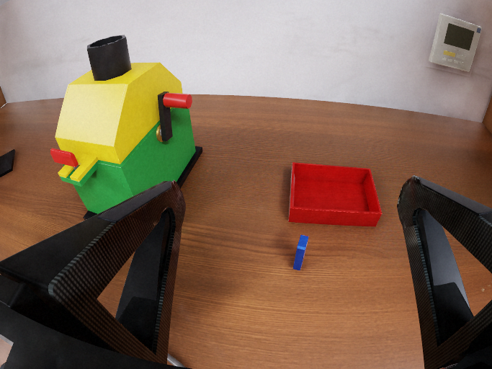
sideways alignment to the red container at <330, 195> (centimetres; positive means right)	7.0
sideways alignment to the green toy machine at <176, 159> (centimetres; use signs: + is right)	-15.2
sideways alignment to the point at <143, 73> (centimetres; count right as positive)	-15.5
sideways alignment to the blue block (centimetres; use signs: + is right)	1.6
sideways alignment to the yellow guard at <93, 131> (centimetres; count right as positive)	-20.2
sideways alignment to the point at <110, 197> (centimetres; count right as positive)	-21.0
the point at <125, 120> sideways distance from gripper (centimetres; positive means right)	-16.4
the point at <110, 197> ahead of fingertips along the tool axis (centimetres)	13.5
